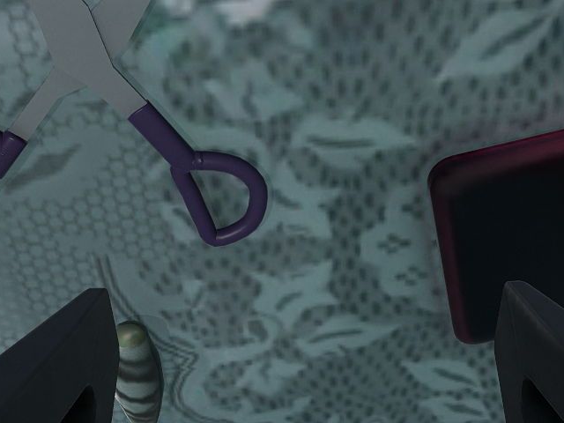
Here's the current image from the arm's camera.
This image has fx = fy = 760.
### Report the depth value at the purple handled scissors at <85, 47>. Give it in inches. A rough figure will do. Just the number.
8

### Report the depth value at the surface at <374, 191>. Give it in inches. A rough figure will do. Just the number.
9

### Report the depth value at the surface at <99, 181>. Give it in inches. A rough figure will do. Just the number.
9

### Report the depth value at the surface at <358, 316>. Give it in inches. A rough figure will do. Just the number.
11

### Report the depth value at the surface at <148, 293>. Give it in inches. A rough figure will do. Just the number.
10

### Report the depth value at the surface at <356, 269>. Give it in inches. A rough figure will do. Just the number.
10

